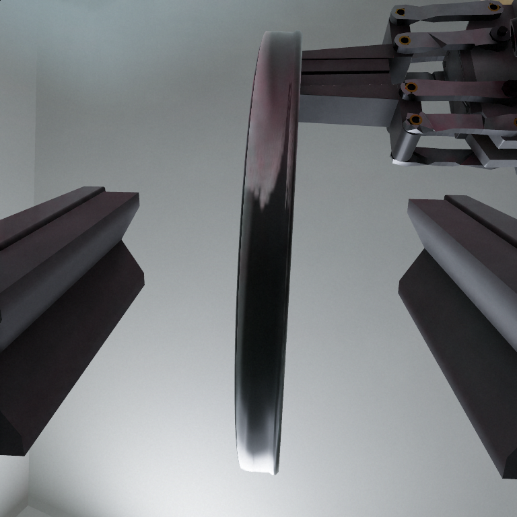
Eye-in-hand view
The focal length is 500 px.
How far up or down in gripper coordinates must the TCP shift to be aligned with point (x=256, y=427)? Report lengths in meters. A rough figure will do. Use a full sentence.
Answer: For the arm to point straight at point (x=256, y=427), its up/down shift in gripper coordinates is 0.07 meters down.
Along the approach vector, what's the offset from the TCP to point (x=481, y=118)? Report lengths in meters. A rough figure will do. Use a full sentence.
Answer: The gripper's remaining advance to be level with point (x=481, y=118) is 0.14 meters.
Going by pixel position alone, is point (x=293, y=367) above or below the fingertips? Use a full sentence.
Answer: In the photo, point (x=293, y=367) is below the fingertips.
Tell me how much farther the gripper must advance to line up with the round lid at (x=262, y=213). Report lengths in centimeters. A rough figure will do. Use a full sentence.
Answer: The remaining forward travel before the fingers are even with the round lid at (x=262, y=213) is 3 centimeters.
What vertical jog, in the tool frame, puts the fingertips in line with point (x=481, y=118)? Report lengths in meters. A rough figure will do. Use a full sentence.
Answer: For the arm to point straight at point (x=481, y=118), its up/down shift in the gripper's own frame is 0.02 meters up.
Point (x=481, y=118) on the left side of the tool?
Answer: No.
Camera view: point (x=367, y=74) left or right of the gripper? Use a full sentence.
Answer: Relative to my fingers, point (x=367, y=74) is on my right.
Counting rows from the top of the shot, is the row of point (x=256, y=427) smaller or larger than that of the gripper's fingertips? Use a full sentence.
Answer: The row number is larger for point (x=256, y=427).
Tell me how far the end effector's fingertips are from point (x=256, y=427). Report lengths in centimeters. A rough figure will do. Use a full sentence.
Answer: The straight-line distance between the gripper tips and point (x=256, y=427) is 8 centimeters.
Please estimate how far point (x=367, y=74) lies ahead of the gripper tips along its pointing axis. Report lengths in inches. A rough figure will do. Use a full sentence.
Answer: The along-axis distance from the fingertips to point (x=367, y=74) works out to 7 inches.
